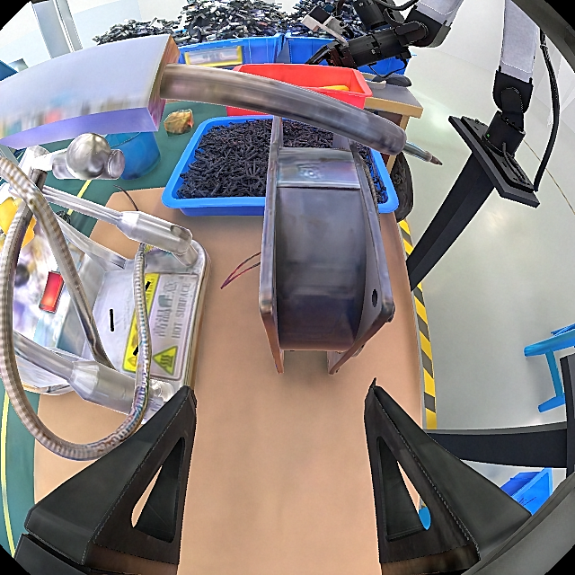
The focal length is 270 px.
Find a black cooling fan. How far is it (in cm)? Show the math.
Pixel: (351, 289)
Edges: (261, 244), (383, 246)
Apparent span = sqrt((383 - 261)^2 + (246 - 244)^2) = 122 px
Physical span: about 3.8 cm
Distance = focal length * physical span / apparent span = 270 * 3.8 / 122 = 8.4 cm
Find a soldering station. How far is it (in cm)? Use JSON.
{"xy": [128, 104], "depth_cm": 5.3}
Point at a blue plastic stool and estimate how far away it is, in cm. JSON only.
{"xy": [561, 336], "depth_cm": 68.3}
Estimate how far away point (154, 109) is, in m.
0.063
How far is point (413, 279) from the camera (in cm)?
69.1
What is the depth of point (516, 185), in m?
0.277
